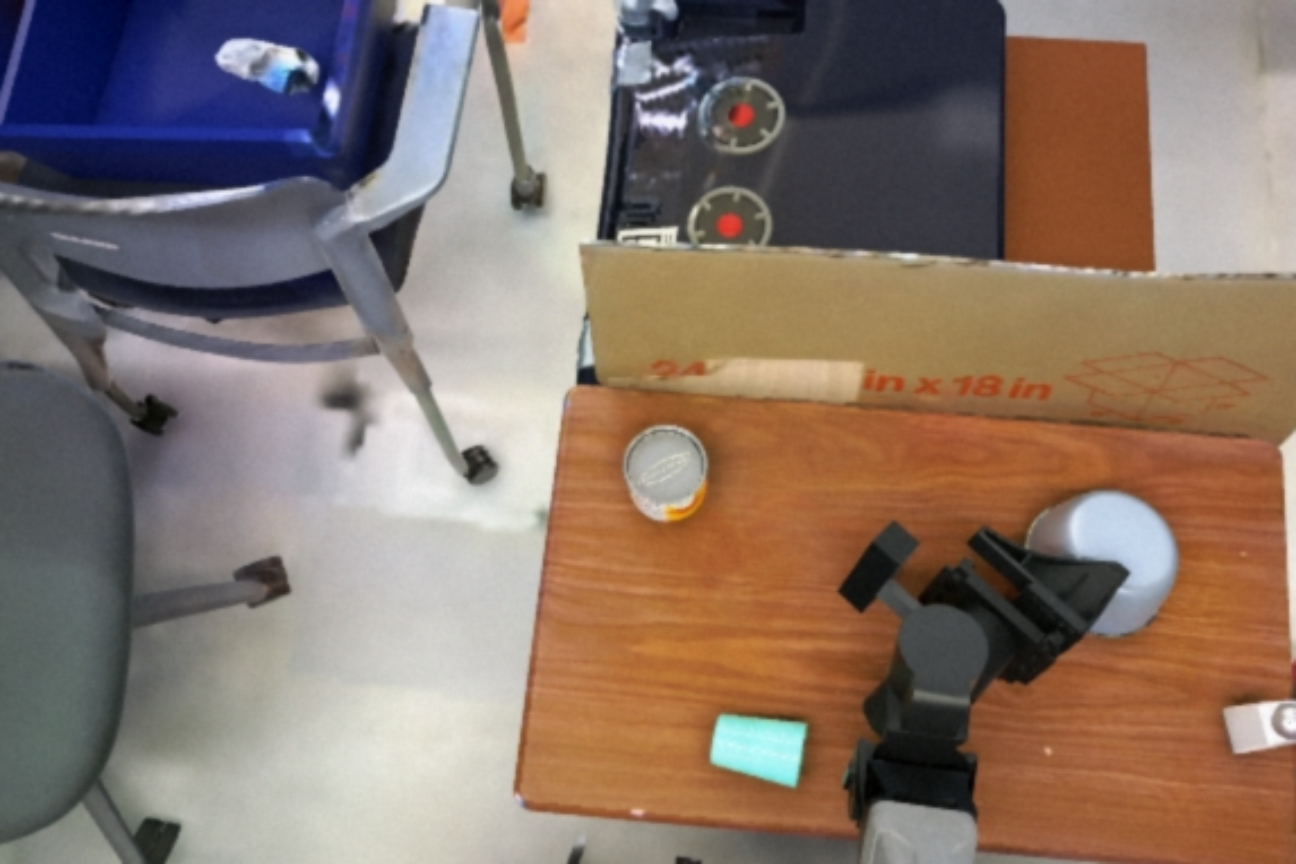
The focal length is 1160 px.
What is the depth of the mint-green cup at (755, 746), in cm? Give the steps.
Physical size ≈ 6.8 cm
Endpoints: (713, 739), (802, 755)
Size in the image = √((802 - 713)² + (755 - 739)²) = 90 px
Depth = focal length × physical size / size in the image = 1160 × 6.8 / 90 = 87.6 cm
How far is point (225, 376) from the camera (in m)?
1.798
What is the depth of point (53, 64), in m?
1.266
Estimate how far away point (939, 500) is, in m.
0.951
